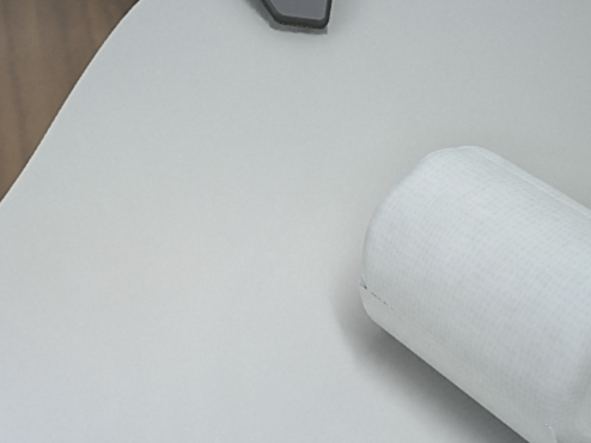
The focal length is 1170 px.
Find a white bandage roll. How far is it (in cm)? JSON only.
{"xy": [446, 240], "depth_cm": 18.4}
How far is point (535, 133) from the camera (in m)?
0.247
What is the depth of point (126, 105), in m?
0.258
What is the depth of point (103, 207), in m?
0.243
